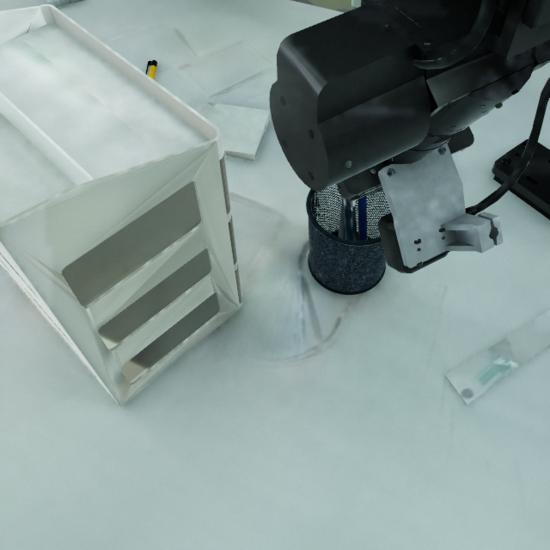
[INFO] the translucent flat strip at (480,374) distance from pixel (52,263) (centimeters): 37.4
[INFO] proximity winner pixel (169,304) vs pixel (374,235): pixel (169,304)
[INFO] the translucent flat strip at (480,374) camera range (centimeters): 49.4
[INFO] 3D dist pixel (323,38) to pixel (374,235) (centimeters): 34.4
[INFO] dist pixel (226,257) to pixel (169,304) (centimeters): 6.1
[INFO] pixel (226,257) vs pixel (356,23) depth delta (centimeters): 21.3
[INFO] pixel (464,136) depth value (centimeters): 37.8
